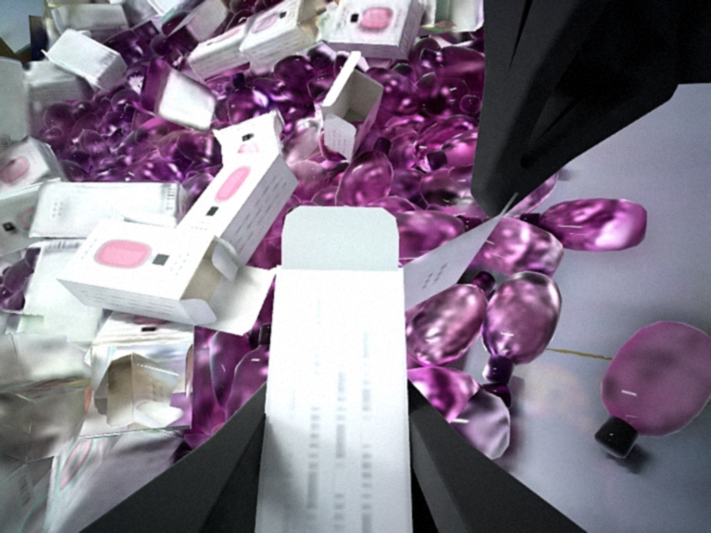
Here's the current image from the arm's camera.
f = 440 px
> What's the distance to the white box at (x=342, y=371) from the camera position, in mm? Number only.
89
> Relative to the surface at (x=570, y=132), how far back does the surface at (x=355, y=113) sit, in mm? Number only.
287
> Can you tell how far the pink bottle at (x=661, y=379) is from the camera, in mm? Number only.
202
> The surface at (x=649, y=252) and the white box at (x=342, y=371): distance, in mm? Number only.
260
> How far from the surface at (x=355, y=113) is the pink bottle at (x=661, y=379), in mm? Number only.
326
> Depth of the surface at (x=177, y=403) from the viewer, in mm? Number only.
225
